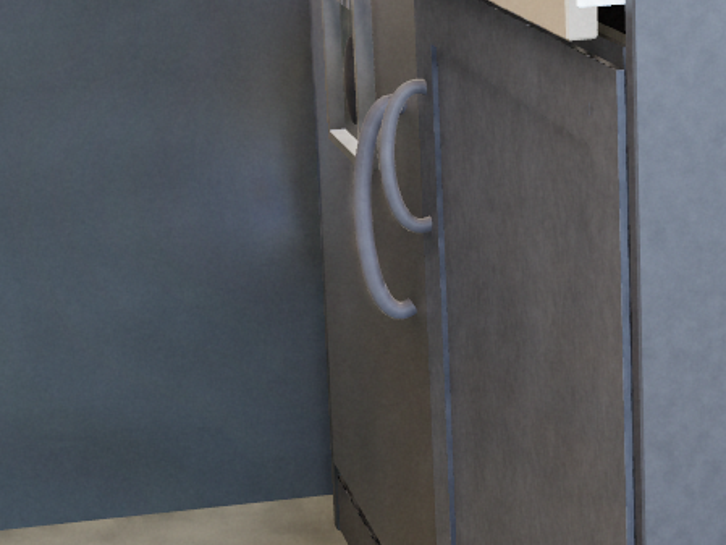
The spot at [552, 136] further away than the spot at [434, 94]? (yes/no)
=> No
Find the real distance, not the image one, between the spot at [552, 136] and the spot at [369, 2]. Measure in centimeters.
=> 37.2 cm
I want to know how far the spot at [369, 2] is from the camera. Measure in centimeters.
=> 130.2 cm
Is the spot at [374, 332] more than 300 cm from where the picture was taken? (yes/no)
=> No
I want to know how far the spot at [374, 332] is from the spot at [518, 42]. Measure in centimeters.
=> 43.9 cm
